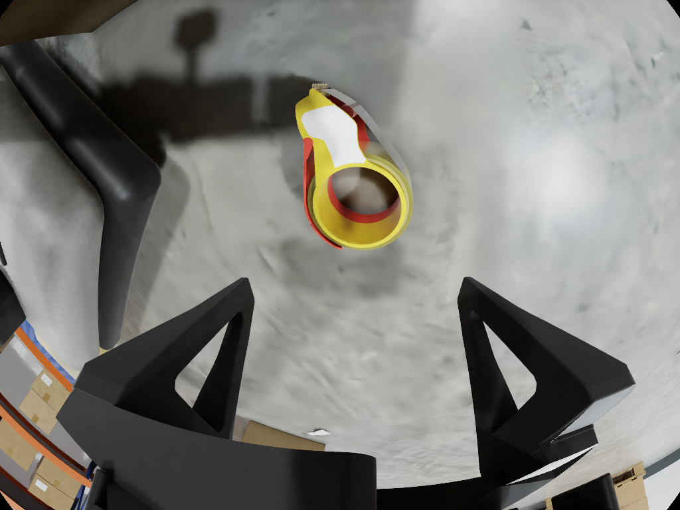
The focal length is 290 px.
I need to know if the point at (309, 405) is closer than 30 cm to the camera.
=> no
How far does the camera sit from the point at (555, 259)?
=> 27.5 cm
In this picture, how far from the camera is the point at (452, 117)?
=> 22.3 cm
